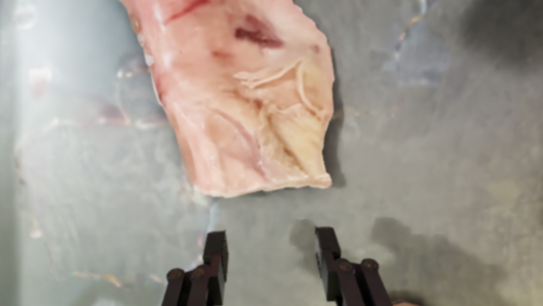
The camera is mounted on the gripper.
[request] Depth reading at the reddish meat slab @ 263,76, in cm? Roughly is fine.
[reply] 20
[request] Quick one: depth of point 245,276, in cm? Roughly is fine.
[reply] 24
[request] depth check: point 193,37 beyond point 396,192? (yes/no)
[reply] no
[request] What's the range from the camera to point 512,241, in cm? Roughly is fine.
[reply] 24
